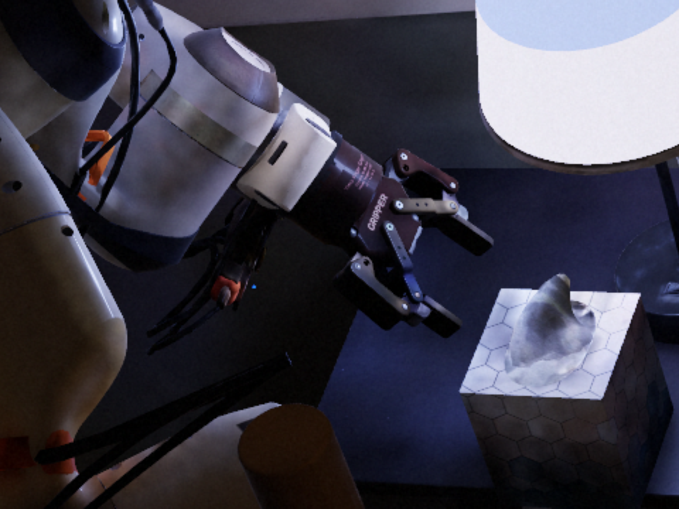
> Distance of the patterned tissue box at (555, 365) from the lens?
(A) 11.8 feet
(B) 6.9 feet
(B)
> Is the spot at pixel (666, 419) further back in the scene than the spot at pixel (211, 215)?
(A) Yes
(B) No
(B)
> If you stretched a string from the patterned tissue box at (555, 365) straight to the spot at pixel (211, 215), how long would it be?
(A) 5.6 feet
(B) 3.6 feet
(C) 2.4 feet
(D) 1.5 feet
(C)
> Find the depth of the spot at pixel (606, 242).
(A) 7.8 feet
(B) 13.3 feet
(A)
> Need depth of the spot at pixel (347, 388) from the camera.
(A) 4.5 feet
(B) 7.6 feet
(B)
